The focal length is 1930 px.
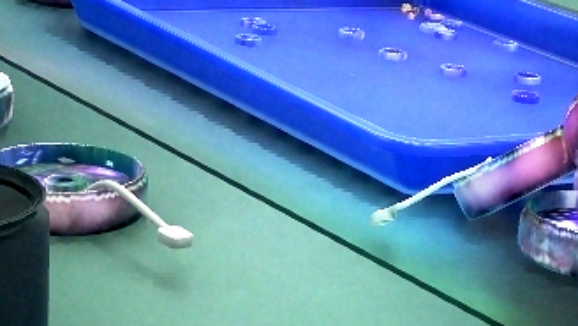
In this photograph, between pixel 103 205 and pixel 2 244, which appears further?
pixel 103 205

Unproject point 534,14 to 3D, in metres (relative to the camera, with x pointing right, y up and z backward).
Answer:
(0.135, 0.081, -1.053)

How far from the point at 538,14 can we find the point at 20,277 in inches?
23.93

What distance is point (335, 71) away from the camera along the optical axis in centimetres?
94.3

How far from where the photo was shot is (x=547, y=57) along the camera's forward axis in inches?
40.52

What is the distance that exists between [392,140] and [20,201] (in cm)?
26.0

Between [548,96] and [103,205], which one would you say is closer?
[103,205]

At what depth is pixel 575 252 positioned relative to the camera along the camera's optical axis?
675mm

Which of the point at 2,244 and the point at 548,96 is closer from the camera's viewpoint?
the point at 2,244

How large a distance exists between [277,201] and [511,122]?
17.7 cm

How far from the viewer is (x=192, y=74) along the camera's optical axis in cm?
90.5

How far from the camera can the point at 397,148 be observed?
0.745 m

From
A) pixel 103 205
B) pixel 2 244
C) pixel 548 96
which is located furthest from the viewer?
pixel 548 96

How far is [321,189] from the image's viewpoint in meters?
0.763

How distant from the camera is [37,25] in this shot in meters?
1.003

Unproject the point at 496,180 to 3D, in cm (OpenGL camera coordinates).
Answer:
(7.6, -0.6, -71.0)

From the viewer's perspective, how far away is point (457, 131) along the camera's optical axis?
85.2cm

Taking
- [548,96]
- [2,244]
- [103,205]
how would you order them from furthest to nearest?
1. [548,96]
2. [103,205]
3. [2,244]

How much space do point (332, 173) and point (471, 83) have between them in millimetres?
182

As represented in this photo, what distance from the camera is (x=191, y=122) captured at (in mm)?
844

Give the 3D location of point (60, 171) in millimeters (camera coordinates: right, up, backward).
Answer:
(-87, -3, -738)

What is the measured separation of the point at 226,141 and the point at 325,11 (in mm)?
285

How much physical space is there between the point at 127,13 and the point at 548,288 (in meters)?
0.322
